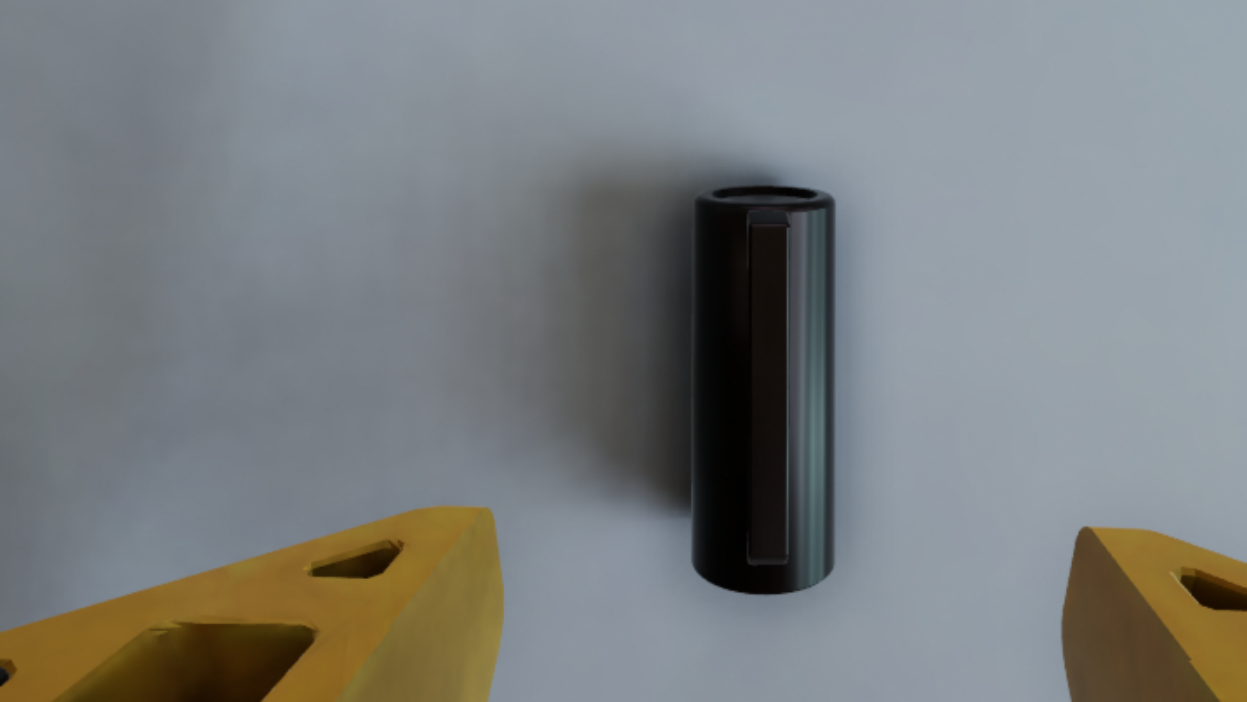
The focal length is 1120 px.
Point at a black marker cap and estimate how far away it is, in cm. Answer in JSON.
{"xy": [787, 437], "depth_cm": 11.9}
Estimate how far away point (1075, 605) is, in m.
0.090
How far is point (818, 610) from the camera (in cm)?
14.4
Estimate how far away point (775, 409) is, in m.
0.119
